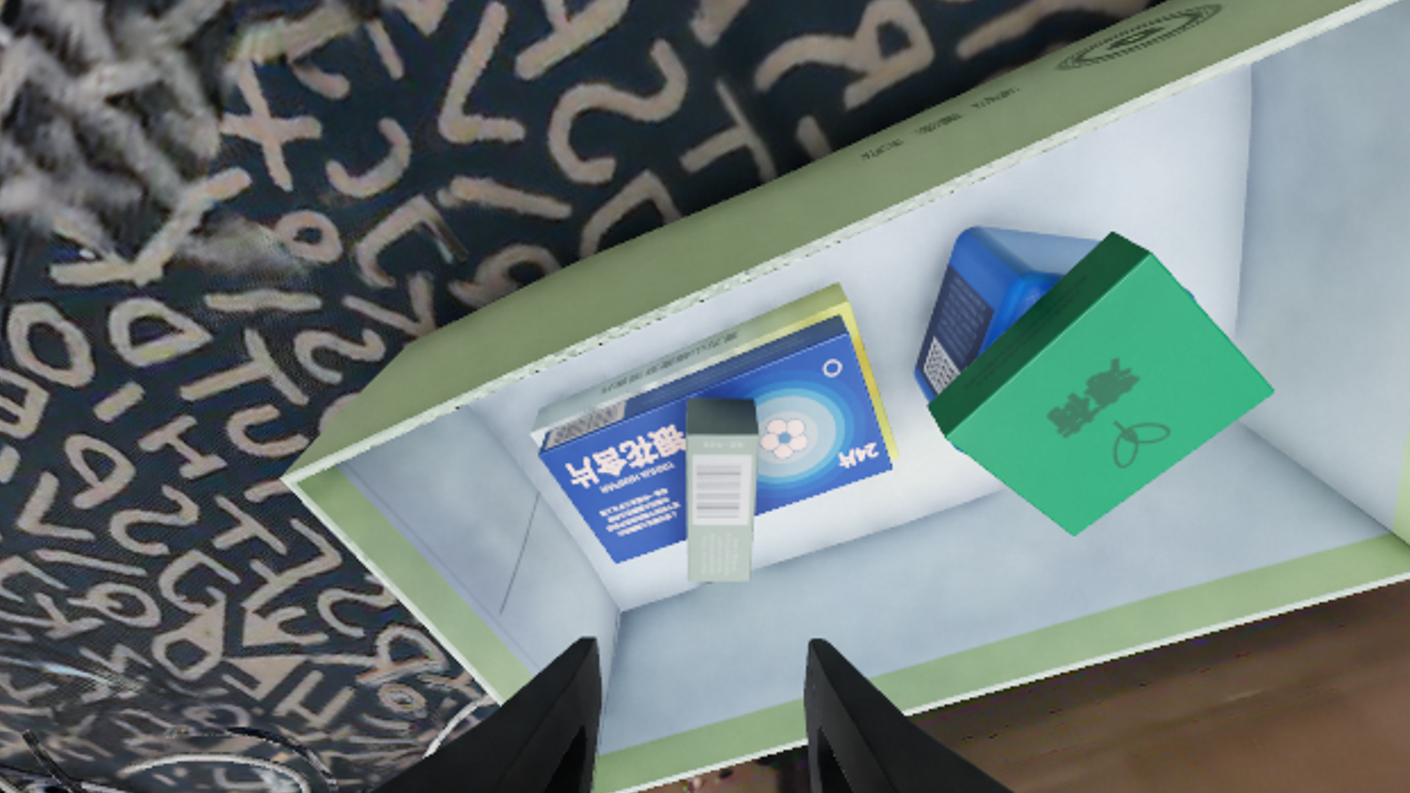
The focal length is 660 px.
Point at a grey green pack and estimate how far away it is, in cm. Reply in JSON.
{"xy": [732, 432], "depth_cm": 19.1}
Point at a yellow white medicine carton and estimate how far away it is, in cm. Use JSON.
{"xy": [766, 323], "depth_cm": 21.9}
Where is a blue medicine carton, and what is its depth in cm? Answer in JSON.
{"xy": [600, 457], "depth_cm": 22.1}
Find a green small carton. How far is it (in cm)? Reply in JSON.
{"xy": [1118, 387], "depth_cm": 16.5}
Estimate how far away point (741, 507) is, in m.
0.21
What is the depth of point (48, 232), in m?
0.21
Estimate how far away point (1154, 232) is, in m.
0.21
